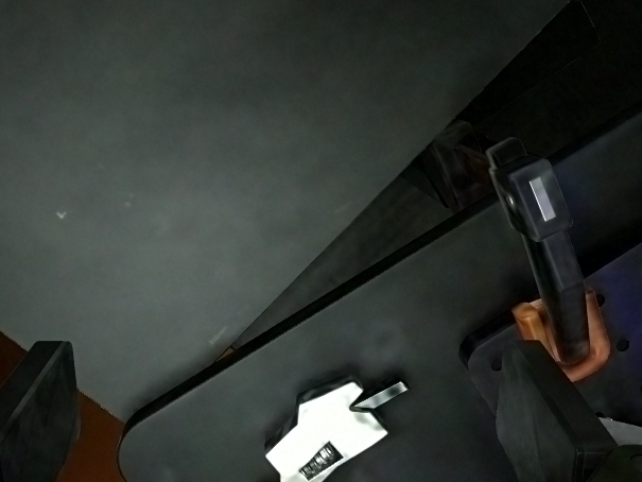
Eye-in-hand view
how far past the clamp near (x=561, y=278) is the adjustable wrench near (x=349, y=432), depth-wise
4.2 centimetres
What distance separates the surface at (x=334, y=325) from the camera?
30.2 centimetres
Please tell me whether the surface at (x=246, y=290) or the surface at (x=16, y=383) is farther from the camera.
The surface at (x=246, y=290)
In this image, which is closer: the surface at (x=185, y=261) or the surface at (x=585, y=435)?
The surface at (x=585, y=435)
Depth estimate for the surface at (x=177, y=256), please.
30.0 centimetres
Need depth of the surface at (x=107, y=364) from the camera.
30.9 centimetres
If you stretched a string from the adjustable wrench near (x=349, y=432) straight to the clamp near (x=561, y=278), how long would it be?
11.2 centimetres
